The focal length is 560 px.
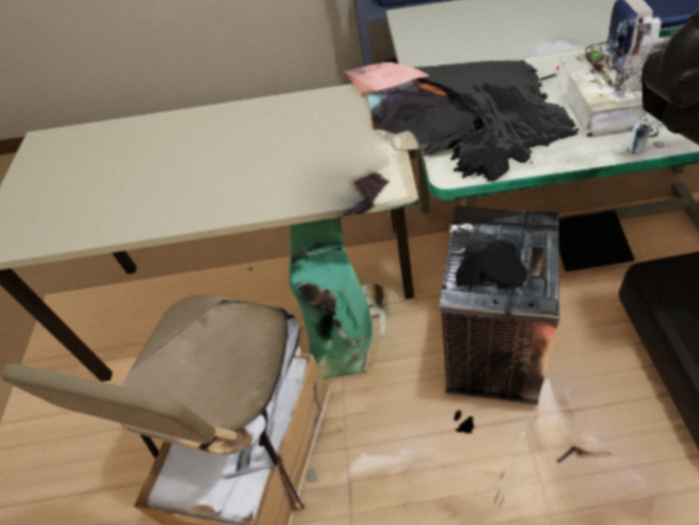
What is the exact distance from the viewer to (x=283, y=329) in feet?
5.097

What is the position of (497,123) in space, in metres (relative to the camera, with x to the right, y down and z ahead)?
(0.405, -0.380, 1.486)

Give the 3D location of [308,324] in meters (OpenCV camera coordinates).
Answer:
(-0.117, 0.182, 1.683)

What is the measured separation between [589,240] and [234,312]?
130.4 cm

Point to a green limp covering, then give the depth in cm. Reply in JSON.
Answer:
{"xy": [333, 303], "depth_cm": 157.4}

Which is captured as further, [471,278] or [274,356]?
[274,356]

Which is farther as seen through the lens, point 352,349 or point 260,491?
point 352,349

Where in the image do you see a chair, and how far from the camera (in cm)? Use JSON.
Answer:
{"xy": [190, 396], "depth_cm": 146.9}

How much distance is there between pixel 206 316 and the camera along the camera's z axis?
1614mm

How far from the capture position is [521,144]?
1.454 metres

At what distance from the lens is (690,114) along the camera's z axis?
1.002m

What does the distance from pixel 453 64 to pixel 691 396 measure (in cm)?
118.3

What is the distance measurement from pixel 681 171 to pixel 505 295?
1.409 m

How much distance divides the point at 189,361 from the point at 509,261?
876 mm

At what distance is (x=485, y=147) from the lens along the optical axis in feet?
4.641

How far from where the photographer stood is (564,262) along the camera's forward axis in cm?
199.3

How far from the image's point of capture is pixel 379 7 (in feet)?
7.142

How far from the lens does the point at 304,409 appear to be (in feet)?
5.532

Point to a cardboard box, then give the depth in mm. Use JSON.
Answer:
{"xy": [280, 508], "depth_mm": 1576}

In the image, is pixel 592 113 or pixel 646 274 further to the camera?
pixel 646 274

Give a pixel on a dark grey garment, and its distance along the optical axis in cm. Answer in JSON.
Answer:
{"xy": [415, 122], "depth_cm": 154.7}

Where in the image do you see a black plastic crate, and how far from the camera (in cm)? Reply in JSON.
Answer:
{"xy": [505, 364], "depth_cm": 158.6}
